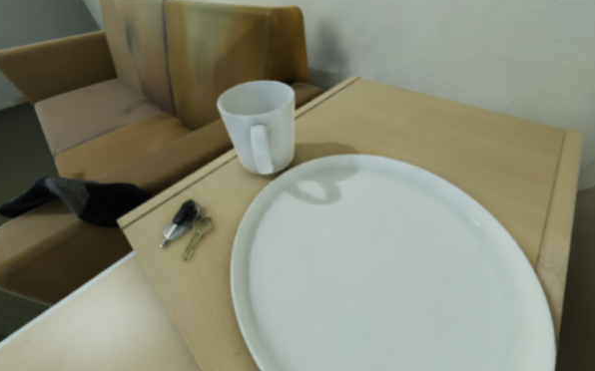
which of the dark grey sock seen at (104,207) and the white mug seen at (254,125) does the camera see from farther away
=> The dark grey sock.
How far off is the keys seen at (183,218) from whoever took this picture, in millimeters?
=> About 251 mm.
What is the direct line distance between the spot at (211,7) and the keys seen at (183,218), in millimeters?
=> About 665 mm.
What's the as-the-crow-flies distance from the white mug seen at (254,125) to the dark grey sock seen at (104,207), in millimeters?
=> About 264 mm.
